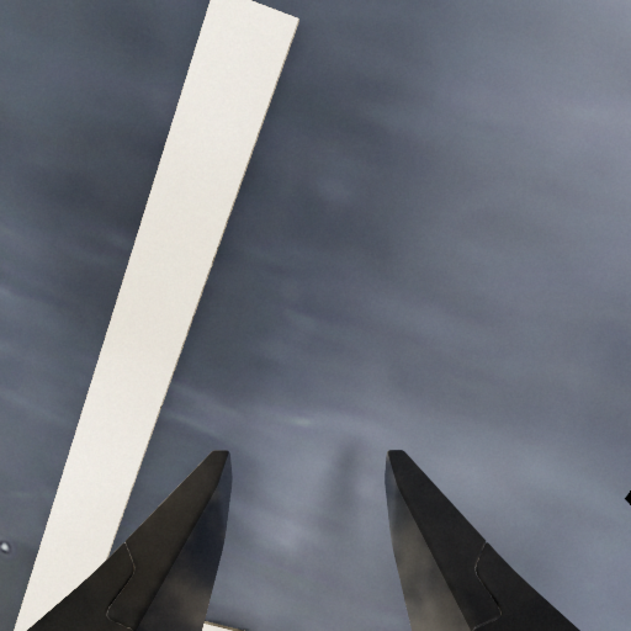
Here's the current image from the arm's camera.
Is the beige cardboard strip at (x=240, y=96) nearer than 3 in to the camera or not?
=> No
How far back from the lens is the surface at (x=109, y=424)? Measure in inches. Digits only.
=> 6.6
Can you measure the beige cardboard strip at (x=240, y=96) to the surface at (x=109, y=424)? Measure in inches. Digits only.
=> 4.6
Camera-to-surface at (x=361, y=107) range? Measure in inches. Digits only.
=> 5.3
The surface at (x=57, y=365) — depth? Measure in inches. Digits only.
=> 6.7
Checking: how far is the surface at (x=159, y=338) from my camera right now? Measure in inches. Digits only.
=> 6.2
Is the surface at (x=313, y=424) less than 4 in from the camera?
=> No
